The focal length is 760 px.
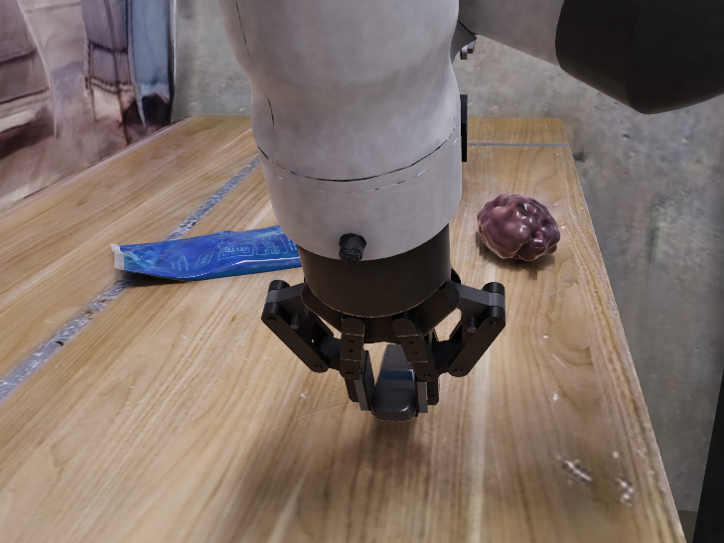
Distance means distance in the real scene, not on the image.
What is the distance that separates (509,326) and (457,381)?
104 millimetres

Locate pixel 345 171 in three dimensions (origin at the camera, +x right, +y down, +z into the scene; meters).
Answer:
(-0.006, -0.038, 0.287)

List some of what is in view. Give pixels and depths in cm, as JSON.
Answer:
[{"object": "purple toy grapes", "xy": [520, 218], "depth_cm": 73.4}]

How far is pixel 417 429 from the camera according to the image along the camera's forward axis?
1.663ft

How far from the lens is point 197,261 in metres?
0.766

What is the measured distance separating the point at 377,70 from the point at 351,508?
0.272 meters

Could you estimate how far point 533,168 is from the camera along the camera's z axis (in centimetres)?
110.3

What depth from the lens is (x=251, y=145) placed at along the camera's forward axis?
50.62 inches

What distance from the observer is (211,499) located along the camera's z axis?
44.6cm

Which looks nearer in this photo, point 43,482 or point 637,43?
point 637,43

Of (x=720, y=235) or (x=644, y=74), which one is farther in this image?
(x=720, y=235)

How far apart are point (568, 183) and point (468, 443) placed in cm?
62.1

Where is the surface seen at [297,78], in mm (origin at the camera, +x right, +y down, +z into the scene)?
(-22, -66, 260)

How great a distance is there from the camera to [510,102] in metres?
1.439

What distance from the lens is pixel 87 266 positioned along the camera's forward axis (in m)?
0.793

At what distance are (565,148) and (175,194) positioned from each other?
61.1 cm

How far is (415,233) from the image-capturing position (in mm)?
319

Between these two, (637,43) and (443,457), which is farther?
(443,457)
